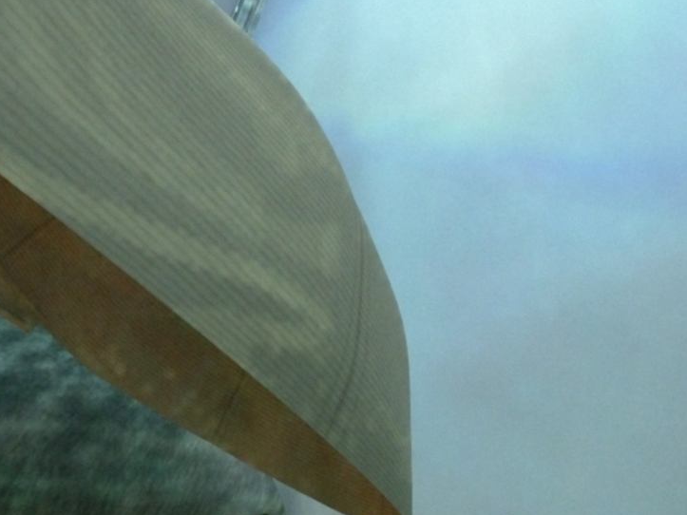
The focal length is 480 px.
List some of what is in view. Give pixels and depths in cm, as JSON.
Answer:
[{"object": "beige cap", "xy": [68, 140], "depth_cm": 6.3}]

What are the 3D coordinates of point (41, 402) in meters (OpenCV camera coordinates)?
(-0.202, 0.102, 0.376)

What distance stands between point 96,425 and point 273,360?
0.37 meters

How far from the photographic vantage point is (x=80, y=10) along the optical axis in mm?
73

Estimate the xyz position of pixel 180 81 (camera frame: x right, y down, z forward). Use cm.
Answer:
(-2.4, -2.7, 8.0)

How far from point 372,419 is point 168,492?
35.8cm

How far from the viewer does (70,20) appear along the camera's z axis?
71 mm

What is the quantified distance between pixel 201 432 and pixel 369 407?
0.16 metres

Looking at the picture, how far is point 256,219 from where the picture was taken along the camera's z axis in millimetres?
77

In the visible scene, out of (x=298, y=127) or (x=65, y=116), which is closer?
(x=65, y=116)

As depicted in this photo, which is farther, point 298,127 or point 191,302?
point 298,127

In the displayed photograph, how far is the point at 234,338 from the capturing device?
0.227 ft

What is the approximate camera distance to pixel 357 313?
93 mm

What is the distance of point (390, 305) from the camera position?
0.393 feet

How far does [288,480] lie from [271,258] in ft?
0.52

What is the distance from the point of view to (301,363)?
7.6 cm

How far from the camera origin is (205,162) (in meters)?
0.07

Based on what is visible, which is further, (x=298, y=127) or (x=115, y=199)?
(x=298, y=127)
